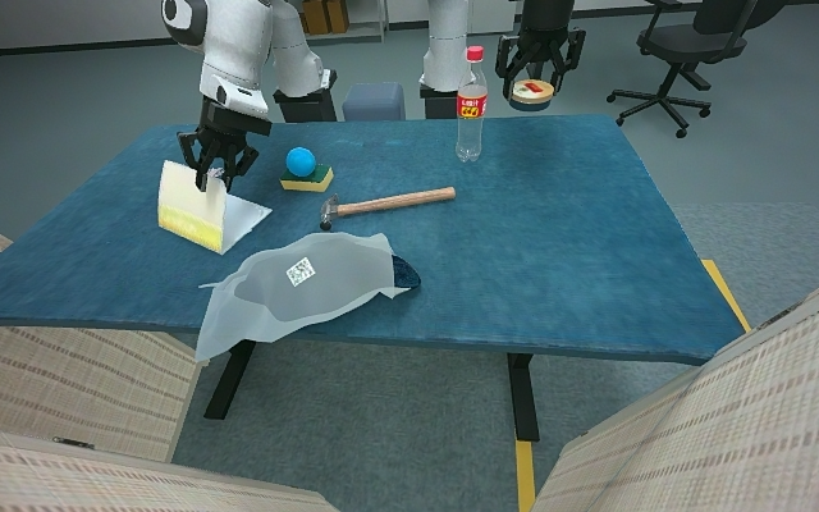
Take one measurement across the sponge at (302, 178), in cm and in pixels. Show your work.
Real size ≈ 11.9 cm
Edge pixels: (280, 178), (332, 178)
Size in the image = 332 - 280 = 52 px
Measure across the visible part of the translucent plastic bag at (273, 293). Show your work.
Real size ≈ 29.0 cm
Edge pixels: (203, 319), (392, 251)
Size in the image = sqrt((392 - 203)^2 + (319 - 251)^2) = 201 px
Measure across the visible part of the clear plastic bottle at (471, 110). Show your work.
Real size ≈ 20.8 cm
Edge pixels: (470, 159), (473, 61)
Size in the image = sqrt((473 - 470)^2 + (159 - 61)^2) = 98 px
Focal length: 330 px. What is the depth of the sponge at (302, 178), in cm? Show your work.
Depth = focal length * real size / size in the image = 330 * 11.9 / 52 = 75.5 cm
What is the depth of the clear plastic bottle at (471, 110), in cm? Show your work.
Depth = focal length * real size / size in the image = 330 * 20.8 / 98 = 70.0 cm
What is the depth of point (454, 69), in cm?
100.3
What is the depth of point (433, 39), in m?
0.963
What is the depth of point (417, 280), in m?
0.552
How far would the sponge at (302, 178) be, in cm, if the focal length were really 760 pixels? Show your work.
Depth = focal length * real size / size in the image = 760 * 11.9 / 52 = 173.9 cm
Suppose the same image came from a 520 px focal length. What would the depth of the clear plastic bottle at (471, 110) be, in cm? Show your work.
Depth = focal length * real size / size in the image = 520 * 20.8 / 98 = 110.4 cm
